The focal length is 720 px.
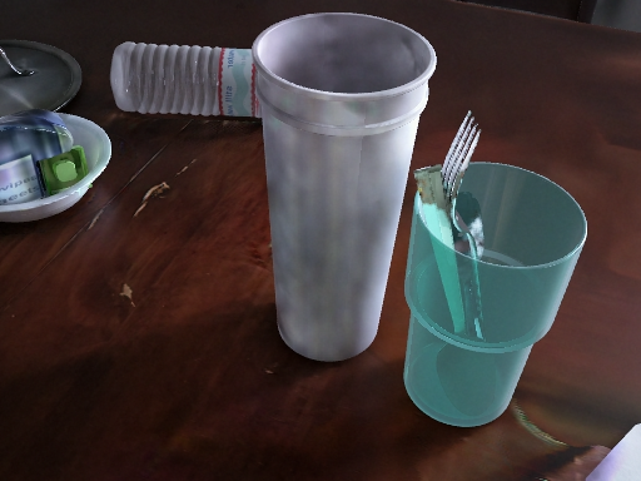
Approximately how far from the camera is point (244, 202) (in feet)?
1.934

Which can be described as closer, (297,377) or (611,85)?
(297,377)

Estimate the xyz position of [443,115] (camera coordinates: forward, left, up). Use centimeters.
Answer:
(70.4, -12.0, 12.1)

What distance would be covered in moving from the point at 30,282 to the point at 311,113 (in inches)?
11.03

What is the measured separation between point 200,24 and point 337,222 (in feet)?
1.774

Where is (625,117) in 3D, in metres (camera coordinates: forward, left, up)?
(0.714, -0.301, 0.122)

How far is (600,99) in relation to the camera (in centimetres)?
73.9

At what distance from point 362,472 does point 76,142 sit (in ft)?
1.234

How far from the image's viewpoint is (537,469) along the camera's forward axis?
0.412 m

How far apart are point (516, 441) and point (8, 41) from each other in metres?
0.660

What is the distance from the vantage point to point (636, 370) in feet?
1.541

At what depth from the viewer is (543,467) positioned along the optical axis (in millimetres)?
413

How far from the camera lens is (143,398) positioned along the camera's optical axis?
439 millimetres

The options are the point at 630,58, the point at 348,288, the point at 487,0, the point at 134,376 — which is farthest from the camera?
the point at 487,0

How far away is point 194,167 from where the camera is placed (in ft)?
2.048

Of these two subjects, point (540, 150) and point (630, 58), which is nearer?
point (540, 150)

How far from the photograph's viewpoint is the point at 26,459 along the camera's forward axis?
0.406 metres
